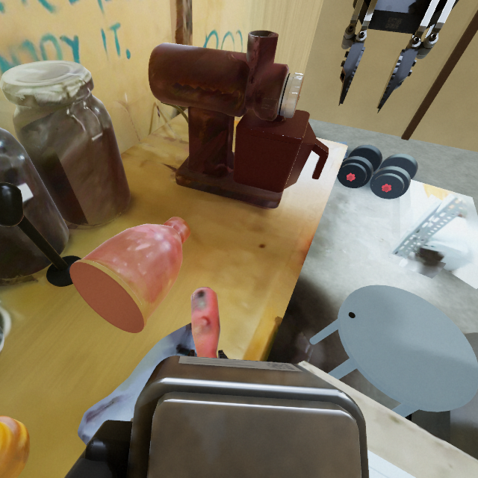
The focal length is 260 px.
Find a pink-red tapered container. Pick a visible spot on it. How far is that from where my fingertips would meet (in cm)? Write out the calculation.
Where the fingertips would meet: at (206, 355), depth ≈ 19.7 cm
Pink-red tapered container: at (131, 294), depth ≈ 25.2 cm
Ahead = object depth - fingertip depth = 25.2 - 19.7 = 5.5 cm
Right of the fingertips ≈ -7.0 cm
Down from the fingertips ≈ -3.3 cm
Total distance = √(ahead² + right² + down²) = √(5.5² + (-7.0)² + (-3.3)²) = 9.5 cm
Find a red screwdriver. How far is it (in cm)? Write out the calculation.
Position in the image: (205, 324)
Opposite edges: (191, 322), (220, 321)
Apparent size = √((220 - 191)² + (322 - 321)²) = 29 px
Real size ≈ 2.1 cm
Depth = focal length · real size / apparent size = 260 · 2.1 / 29 = 18.8 cm
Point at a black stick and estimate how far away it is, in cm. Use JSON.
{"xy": [13, 212], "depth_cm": 26.2}
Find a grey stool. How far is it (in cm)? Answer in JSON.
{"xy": [414, 367], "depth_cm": 59.3}
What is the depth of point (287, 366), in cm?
6.3
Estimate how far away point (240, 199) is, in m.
0.48
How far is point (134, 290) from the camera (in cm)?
25.7
